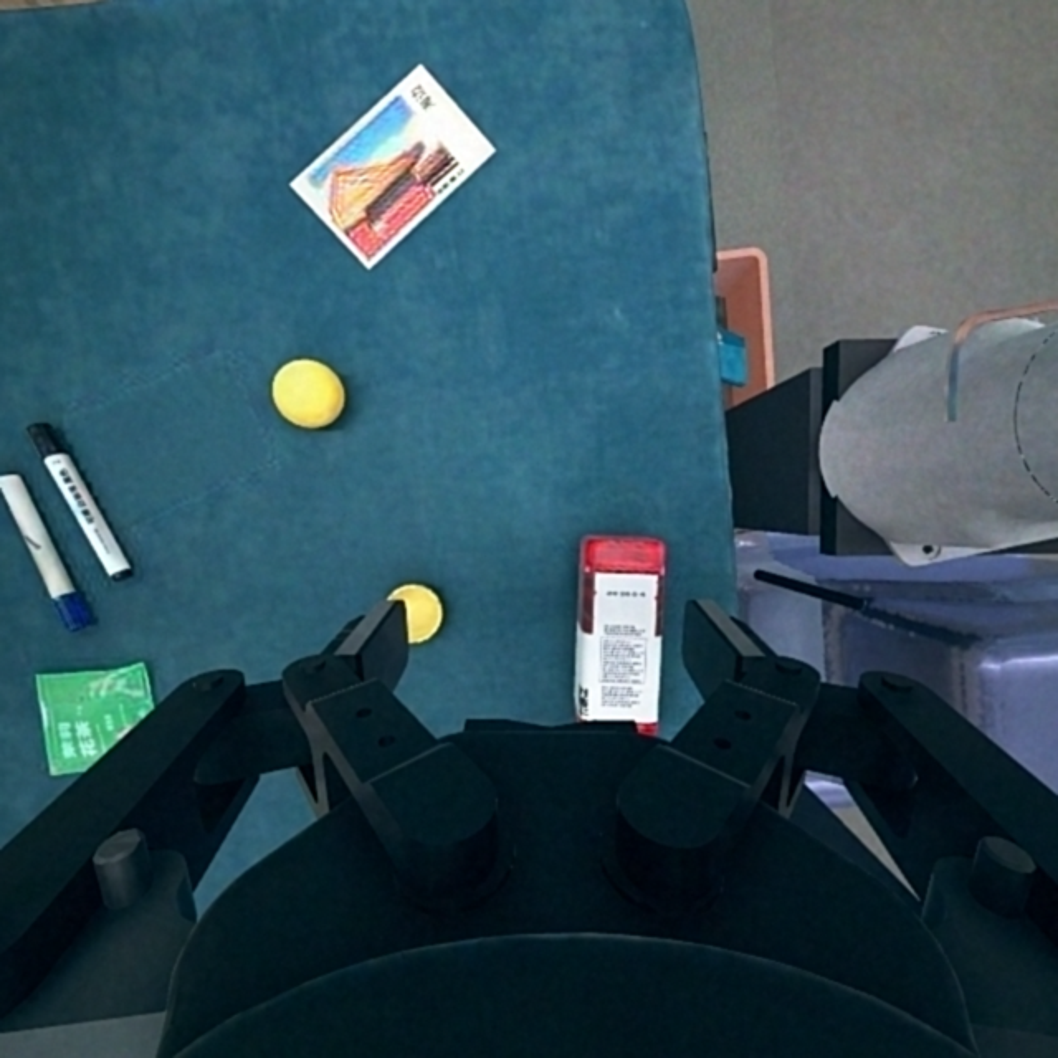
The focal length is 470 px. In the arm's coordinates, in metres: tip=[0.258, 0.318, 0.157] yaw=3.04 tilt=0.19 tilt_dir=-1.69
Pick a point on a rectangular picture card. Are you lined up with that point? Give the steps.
Rectangular picture card: pixel (414, 121)
Spot straight below the gripper: (538, 550)
Gap right in the image: about -0.099 m
Gap up in the image: about 0.351 m
Image right, in the arm's axes = (cos(yaw), sin(yaw)) = (cos(3.04), sin(3.04)) = (-0.995, 0.101)
Image up, in the arm's axes = (-sin(yaw), cos(yaw)) = (-0.101, -0.995)
Move = gap right * image right + gap up * image up = -0.099 * (-0.995, 0.101) + 0.351 * (-0.101, -0.995) = (0.063, -0.359) m
Target = tip + move = (0.258, 0.318) + (0.063, -0.359) = (0.321, -0.041) m
Length of the move = sqrt(0.063^2 + (-0.359)^2) = 0.364 m
Lined up (within 0.02 m)? 0.364 >= 0.02, so no
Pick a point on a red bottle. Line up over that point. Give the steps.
Red bottle: pixel (622, 594)
Spot straight below the gripper: (538, 550)
Gap right in the image: about 0.060 m
Gap up in the image: about -0.027 m
Image right, in the arm's axes = (cos(yaw), sin(yaw)) = (cos(3.04), sin(3.04)) = (-0.995, 0.101)
Image up, in the arm's axes = (-sin(yaw), cos(yaw)) = (-0.101, -0.995)
Move = gap right * image right + gap up * image up = 0.060 * (-0.995, 0.101) + (-0.027) * (-0.101, -0.995) = (-0.057, 0.033) m
Target = tip + move = (0.258, 0.318) + (-0.057, 0.033) = (0.201, 0.351) m
Length of the move = sqrt((-0.057)^2 + 0.033^2) = 0.066 m
Lined up before moving (within 0.02 m)? 0.066 >= 0.02, so no
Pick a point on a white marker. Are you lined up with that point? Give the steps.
White marker: pixel (80, 501)
Spot straight below the gripper: (538, 550)
Gap right in the image: about -0.377 m
Gap up in the image: about 0.043 m
Image right, in the arm's axes = (cos(yaw), sin(yaw)) = (cos(3.04), sin(3.04)) = (-0.995, 0.101)
Image up, in the arm's axes = (-sin(yaw), cos(yaw)) = (-0.101, -0.995)
Move = gap right * image right + gap up * image up = -0.377 * (-0.995, 0.101) + 0.043 * (-0.101, -0.995) = (0.371, -0.081) m
Target = tip + move = (0.258, 0.318) + (0.371, -0.081) = (0.629, 0.237) m
Length of the move = sqrt(0.371^2 + (-0.081)^2) = 0.380 m
Lined up (within 0.02 m)? 0.380 >= 0.02, so no
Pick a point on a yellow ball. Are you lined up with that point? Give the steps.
Yellow ball: pixel (303, 405)
Spot straight below the gripper: (538, 550)
Gap right in the image: about -0.174 m
Gap up in the image: about 0.113 m
Image right, in the arm's axes = (cos(yaw), sin(yaw)) = (cos(3.04), sin(3.04)) = (-0.995, 0.101)
Image up, in the arm's axes = (-sin(yaw), cos(yaw)) = (-0.101, -0.995)
Move = gap right * image right + gap up * image up = -0.174 * (-0.995, 0.101) + 0.113 * (-0.101, -0.995) = (0.162, -0.130) m
Target = tip + move = (0.258, 0.318) + (0.162, -0.130) = (0.420, 0.188) m
Length of the move = sqrt(0.162^2 + (-0.130)^2) = 0.208 m
Lined up (within 0.02 m)? 0.208 >= 0.02, so no
